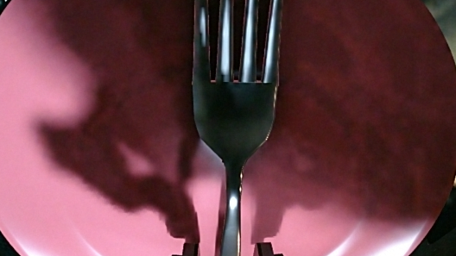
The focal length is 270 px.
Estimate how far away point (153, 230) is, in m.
0.122
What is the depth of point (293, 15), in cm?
6.3
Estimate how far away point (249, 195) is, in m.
0.109
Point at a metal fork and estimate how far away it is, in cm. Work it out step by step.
Position in the image: (217, 107)
Opposite edges: (197, 128), (271, 130)
Size in the image = √((271 - 197)² + (130 - 128)²) = 74 px
Physical size ≈ 2.3 cm
Depth = focal length × physical size / size in the image = 270 × 2.3 / 74 = 8.4 cm
